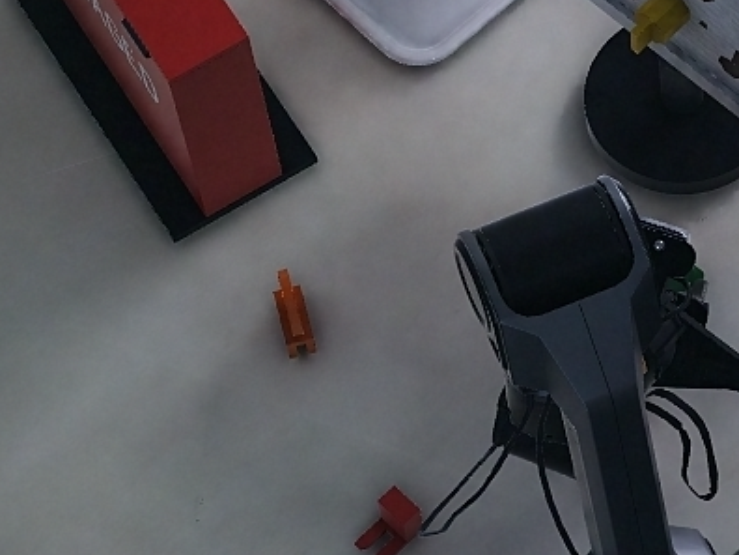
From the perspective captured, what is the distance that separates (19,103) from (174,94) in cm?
23.8

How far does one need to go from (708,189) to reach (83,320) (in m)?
0.418

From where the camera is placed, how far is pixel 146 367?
2868 millimetres

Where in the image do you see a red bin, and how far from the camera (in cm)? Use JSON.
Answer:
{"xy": [191, 62], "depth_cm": 274.2}

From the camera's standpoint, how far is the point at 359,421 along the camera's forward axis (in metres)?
2.836

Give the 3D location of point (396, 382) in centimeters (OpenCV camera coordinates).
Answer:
(1.7, 6.7, 284.6)

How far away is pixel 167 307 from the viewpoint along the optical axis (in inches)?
113.60

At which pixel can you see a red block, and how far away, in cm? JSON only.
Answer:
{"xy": [392, 503], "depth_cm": 277.4}

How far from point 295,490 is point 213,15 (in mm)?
310

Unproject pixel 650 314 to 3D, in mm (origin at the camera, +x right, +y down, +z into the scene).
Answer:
(154, 20, 2409)

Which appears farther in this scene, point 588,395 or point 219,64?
point 219,64

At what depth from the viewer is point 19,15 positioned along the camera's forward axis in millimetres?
2995

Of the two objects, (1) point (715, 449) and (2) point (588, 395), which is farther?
(1) point (715, 449)

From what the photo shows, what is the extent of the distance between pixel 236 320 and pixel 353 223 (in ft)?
0.335

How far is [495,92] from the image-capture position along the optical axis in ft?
9.624

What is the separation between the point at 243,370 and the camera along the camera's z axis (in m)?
2.860

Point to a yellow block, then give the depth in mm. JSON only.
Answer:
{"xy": [665, 2], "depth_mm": 2774}

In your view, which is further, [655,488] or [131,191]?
[131,191]

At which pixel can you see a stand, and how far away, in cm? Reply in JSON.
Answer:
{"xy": [685, 124], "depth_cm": 288.7}

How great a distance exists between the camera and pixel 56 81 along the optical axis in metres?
2.969

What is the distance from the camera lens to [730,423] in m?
2.810
